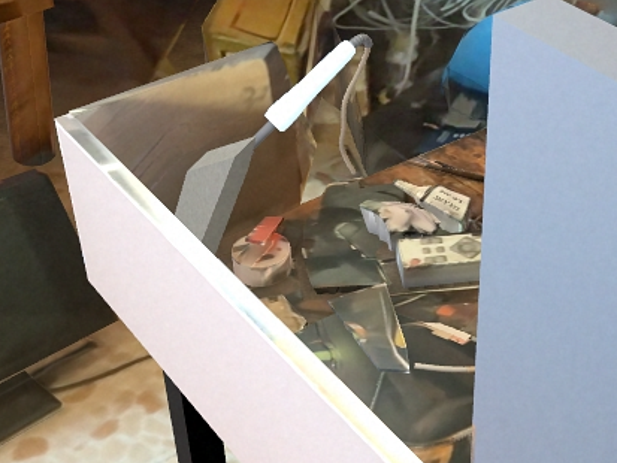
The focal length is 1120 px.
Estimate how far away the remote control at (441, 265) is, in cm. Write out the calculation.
True size ~ 4.6 cm
Edge pixels: (438, 234), (443, 283)
Apparent size = sqrt((443 - 438)**2 + (283 - 234)**2) = 49 px
Distance from the camera = focal length * true size / apparent size = 1120 * 4.6 / 49 = 105.1 cm
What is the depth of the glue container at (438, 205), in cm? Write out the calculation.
True size ~ 6.4 cm
Edge pixels: (408, 192), (468, 218)
Apparent size = sqrt((468 - 408)**2 + (218 - 192)**2) = 65 px
Distance from the camera = focal length * true size / apparent size = 1120 * 6.4 / 65 = 110.3 cm
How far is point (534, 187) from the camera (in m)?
0.443
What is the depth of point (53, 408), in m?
1.793
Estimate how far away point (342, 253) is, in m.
1.015
